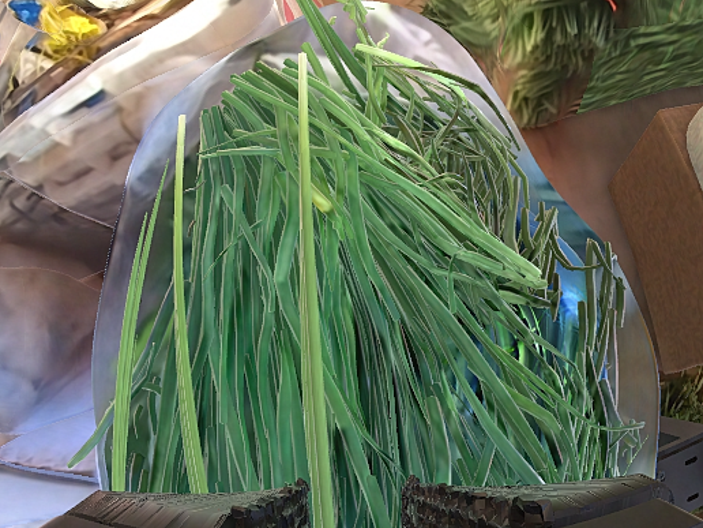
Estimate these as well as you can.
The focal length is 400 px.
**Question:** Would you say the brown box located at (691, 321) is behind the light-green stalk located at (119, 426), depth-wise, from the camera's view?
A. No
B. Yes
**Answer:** B.

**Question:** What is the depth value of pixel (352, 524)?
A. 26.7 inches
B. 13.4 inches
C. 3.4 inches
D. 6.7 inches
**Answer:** D.

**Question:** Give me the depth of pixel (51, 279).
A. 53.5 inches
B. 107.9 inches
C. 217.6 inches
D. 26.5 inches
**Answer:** D.

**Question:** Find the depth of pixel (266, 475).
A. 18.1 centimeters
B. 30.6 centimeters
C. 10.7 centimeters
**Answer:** A.

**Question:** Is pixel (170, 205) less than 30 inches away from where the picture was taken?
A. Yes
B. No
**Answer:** A.

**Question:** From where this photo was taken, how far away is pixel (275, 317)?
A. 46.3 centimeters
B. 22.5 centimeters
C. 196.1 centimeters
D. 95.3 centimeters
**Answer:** B.

